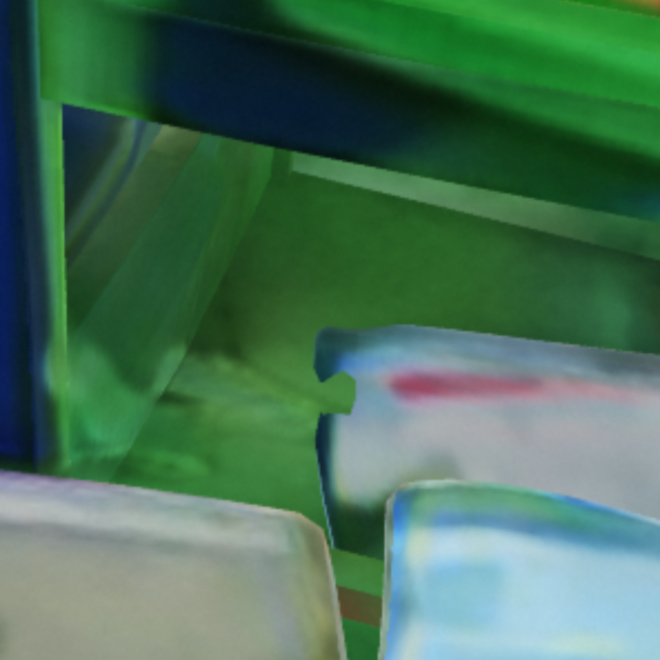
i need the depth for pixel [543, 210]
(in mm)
488 mm.
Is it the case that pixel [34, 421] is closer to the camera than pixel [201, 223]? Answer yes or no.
Yes.
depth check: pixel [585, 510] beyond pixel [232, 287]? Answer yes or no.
No.
